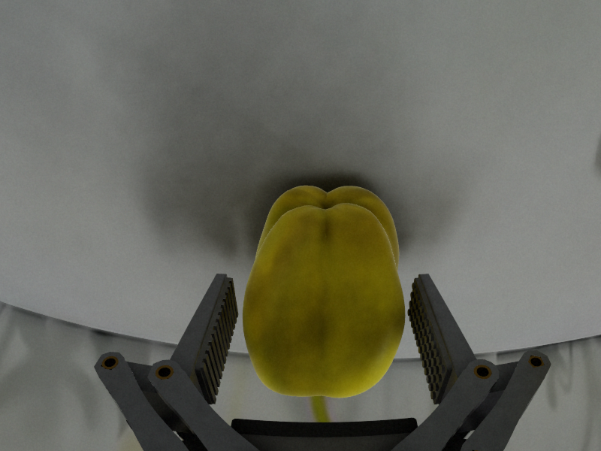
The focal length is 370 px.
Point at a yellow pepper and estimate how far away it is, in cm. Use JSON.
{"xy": [331, 292], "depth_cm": 12.2}
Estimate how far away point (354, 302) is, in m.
0.12
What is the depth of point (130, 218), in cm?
17.2
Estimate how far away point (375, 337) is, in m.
0.12
